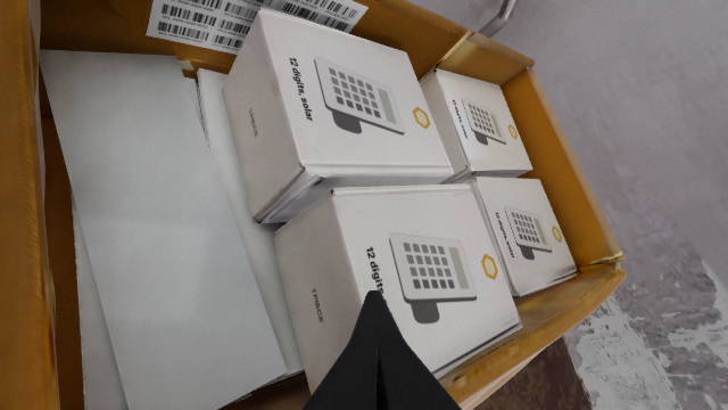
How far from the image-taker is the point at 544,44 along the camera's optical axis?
0.664 metres

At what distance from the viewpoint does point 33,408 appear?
10.4cm

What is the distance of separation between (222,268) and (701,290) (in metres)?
0.677

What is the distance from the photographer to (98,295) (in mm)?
206

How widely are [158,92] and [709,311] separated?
0.761 meters

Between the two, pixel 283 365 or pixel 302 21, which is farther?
pixel 302 21

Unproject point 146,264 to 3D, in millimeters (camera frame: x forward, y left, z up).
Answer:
(222, 136, -37)

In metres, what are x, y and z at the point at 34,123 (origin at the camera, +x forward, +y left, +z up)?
(0.130, 0.120, 0.030)

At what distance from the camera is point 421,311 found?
0.228m

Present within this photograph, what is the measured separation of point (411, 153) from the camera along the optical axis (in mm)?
285

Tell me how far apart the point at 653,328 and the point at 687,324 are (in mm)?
46

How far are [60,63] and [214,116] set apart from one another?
0.100 metres

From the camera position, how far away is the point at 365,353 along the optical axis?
0.296ft

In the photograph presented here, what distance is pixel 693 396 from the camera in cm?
55.8

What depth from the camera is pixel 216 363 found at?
0.220 m

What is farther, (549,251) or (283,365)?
(549,251)

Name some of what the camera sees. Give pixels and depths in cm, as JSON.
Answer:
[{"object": "white box", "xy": [339, 117], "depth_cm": 25.1}, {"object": "white insert", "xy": [141, 170], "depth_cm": 24.2}]

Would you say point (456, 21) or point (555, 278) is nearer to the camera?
point (555, 278)
